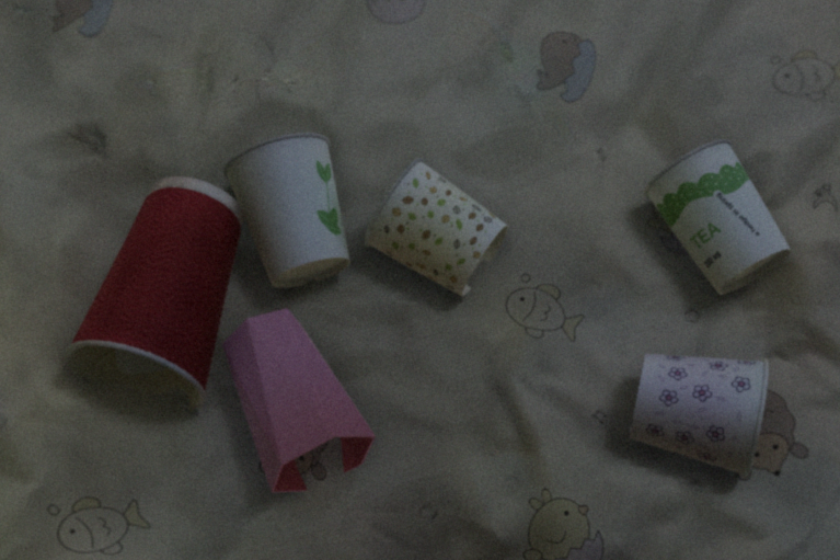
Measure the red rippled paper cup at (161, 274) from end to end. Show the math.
True span ≈ 14.0 cm
Endpoints: (131, 388), (187, 177)
Span in the image = sqrt((187 - 131)^2 + (388 - 177)^2) = 218 px
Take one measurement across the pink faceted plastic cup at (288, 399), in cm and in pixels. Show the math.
True span ≈ 6.1 cm
Endpoints: (245, 414), (340, 383)
Span in the image = sqrt((340 - 245)^2 + (414 - 383)^2) = 100 px
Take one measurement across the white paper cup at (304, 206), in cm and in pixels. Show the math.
True span ≈ 6.0 cm
Endpoints: (246, 222), (337, 198)
Span in the image = sqrt((337 - 246)^2 + (222 - 198)^2) = 94 px
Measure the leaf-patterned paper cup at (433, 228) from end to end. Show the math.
True span ≈ 7.2 cm
Endpoints: (385, 196), (481, 260)
Span in the image = sqrt((481 - 385)^2 + (260 - 196)^2) = 115 px
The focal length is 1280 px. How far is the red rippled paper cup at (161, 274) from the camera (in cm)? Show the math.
Distance from the camera = focal length * true span / span in the image = 1280 * 14.0 / 218 = 82.2 cm
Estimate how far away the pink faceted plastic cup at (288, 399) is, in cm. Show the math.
Distance from the camera = focal length * true span / span in the image = 1280 * 6.1 / 100 = 78.1 cm
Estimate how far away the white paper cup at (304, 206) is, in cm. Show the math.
Distance from the camera = focal length * true span / span in the image = 1280 * 6.0 / 94 = 81.7 cm
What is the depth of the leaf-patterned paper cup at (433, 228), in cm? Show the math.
Distance from the camera = focal length * true span / span in the image = 1280 * 7.2 / 115 = 80.1 cm
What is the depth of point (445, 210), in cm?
80.1
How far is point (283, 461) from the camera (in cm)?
74.0
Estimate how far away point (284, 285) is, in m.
0.84
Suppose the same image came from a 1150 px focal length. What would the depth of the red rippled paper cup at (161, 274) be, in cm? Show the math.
Distance from the camera = focal length * true span / span in the image = 1150 * 14.0 / 218 = 73.9 cm
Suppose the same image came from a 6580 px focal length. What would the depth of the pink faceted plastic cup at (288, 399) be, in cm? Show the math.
Distance from the camera = focal length * true span / span in the image = 6580 * 6.1 / 100 = 401.4 cm
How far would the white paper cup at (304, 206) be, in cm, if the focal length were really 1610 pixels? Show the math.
Distance from the camera = focal length * true span / span in the image = 1610 * 6.0 / 94 = 102.8 cm
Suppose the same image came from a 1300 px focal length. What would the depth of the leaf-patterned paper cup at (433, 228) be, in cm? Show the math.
Distance from the camera = focal length * true span / span in the image = 1300 * 7.2 / 115 = 81.4 cm
